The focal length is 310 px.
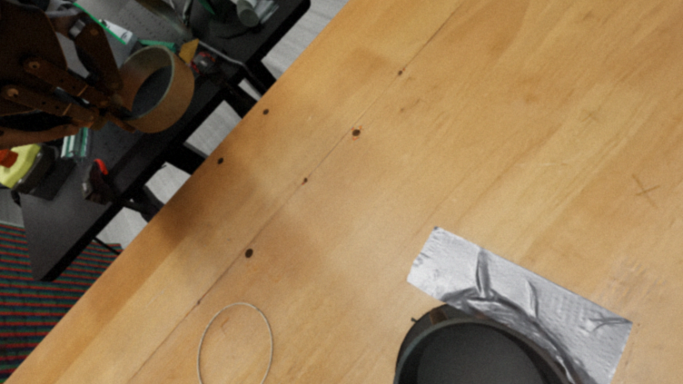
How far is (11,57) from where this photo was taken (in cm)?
20.6

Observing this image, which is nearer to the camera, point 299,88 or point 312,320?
point 312,320

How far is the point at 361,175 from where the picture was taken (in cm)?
28.7

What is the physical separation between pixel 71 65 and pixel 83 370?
1.359ft

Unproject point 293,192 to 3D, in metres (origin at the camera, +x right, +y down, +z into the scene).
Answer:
(-0.048, 0.000, 0.311)

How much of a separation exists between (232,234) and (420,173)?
7.79 inches

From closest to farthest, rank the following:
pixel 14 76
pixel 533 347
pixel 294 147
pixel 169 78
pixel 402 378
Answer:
pixel 533 347
pixel 402 378
pixel 14 76
pixel 294 147
pixel 169 78

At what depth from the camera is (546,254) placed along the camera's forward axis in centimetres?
20.6

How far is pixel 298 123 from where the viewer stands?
0.35 meters

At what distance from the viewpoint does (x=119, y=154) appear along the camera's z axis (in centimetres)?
47.6

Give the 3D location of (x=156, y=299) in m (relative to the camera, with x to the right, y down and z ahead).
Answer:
(-0.195, 0.113, 0.328)

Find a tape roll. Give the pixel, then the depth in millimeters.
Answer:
[183, 94], 295 millimeters

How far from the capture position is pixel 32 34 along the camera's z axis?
0.677 feet

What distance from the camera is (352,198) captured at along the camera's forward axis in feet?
0.92

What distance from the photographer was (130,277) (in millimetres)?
357

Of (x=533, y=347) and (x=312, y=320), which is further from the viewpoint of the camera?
(x=312, y=320)

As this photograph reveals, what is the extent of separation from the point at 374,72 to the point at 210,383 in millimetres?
335

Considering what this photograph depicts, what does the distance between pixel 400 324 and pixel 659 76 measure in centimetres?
25.9
